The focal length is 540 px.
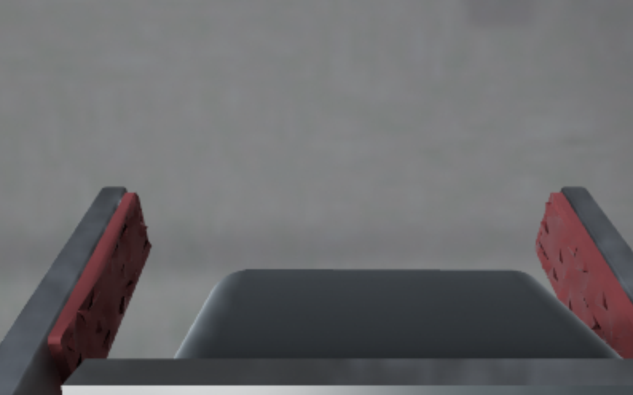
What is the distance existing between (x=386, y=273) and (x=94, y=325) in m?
0.074

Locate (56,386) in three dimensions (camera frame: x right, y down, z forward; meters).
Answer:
(-0.041, 0.030, 0.086)

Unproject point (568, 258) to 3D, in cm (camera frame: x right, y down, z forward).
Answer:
(4.9, 1.2, 10.5)

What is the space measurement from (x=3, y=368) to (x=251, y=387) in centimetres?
7.3

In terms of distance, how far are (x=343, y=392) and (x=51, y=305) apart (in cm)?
8.1

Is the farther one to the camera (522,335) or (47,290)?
(47,290)

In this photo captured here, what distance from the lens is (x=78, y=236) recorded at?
0.102 meters

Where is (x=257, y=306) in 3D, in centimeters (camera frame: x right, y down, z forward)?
(-0.3, 0.6, 3.1)

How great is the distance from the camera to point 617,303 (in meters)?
0.087

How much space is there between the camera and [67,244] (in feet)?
0.328

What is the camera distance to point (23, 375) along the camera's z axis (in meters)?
0.077

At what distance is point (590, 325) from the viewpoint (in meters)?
0.096

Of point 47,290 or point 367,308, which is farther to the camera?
point 47,290

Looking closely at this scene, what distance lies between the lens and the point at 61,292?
0.090 m

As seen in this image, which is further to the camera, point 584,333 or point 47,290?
point 47,290

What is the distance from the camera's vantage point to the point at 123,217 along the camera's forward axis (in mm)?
108

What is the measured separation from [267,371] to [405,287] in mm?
15

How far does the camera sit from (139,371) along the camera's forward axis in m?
0.021

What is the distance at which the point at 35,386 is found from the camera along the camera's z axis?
0.262 feet
